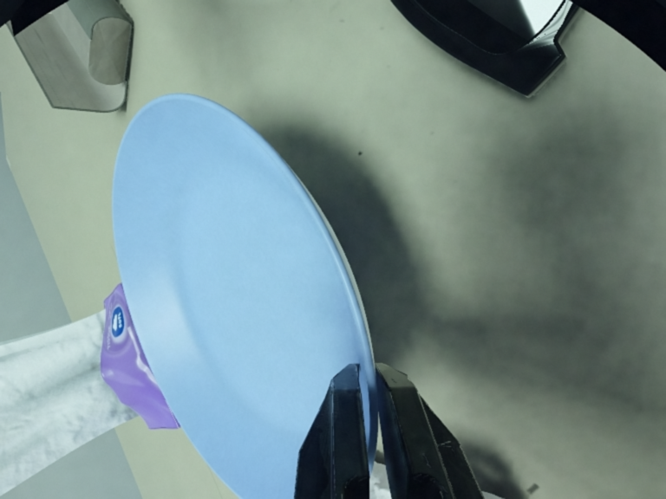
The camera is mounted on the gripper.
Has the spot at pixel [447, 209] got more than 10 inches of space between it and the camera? no
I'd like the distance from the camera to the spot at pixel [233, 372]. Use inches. 8.0 inches
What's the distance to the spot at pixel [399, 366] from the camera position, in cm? 18.2 centimetres
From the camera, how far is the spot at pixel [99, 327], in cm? 29.3 centimetres
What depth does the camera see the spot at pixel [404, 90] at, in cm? 14.2 centimetres
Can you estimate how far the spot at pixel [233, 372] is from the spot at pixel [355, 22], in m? 0.185 metres
